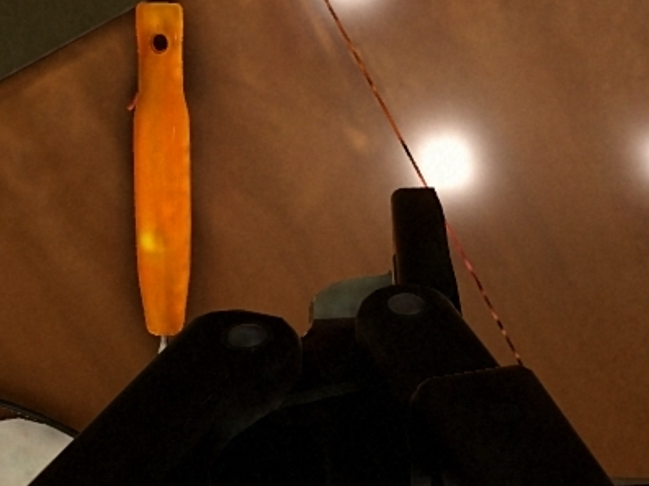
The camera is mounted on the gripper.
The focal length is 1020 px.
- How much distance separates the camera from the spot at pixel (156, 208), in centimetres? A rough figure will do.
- 31 centimeters.
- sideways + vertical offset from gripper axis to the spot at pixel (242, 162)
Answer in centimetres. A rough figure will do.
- 6 centimeters left, 4 centimeters down.
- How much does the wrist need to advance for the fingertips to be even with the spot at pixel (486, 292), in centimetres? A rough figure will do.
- 15 centimeters.
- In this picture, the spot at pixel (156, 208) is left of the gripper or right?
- Left.
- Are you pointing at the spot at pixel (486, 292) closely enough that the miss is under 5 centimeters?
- No.
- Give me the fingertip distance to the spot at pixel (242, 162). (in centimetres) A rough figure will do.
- 17 centimeters.
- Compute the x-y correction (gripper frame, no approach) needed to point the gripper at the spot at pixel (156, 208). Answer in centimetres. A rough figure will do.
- 9 centimeters left, 5 centimeters down.
